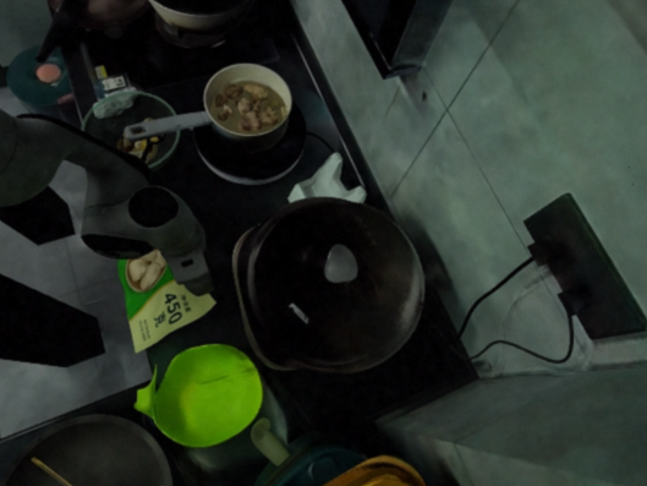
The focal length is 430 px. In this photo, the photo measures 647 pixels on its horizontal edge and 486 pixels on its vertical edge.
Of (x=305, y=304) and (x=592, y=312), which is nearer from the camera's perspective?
(x=592, y=312)

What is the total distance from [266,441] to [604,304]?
543mm

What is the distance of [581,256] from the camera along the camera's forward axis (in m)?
0.517

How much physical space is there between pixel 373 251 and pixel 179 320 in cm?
44.8

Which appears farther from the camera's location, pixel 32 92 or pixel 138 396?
pixel 32 92

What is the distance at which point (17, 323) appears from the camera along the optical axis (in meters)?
1.048

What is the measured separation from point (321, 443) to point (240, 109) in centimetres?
70.4

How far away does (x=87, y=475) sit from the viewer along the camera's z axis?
0.797m

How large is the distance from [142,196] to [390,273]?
412mm

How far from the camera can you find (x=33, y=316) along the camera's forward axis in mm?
1143

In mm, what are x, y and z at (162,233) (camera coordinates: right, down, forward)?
(-253, -16, 677)

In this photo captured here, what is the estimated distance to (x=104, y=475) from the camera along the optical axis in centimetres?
80.1

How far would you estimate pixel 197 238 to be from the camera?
78.2 centimetres

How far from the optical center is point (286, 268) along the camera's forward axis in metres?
0.702

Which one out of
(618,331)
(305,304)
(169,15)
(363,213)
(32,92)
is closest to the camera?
(618,331)

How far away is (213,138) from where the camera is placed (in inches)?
39.03

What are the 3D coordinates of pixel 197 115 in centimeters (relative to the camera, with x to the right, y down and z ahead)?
(-26.8, -27.0, 91.4)

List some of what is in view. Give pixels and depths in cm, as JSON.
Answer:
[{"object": "green plastic water scoop", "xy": [226, 383], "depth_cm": 87.8}, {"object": "round cookware", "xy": [217, 5], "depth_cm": 99.0}, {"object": "saucepan", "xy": [236, 138], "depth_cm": 92.6}, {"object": "dark lid", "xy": [363, 288], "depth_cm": 69.1}, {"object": "black wall socket", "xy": [604, 287], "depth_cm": 50.0}]
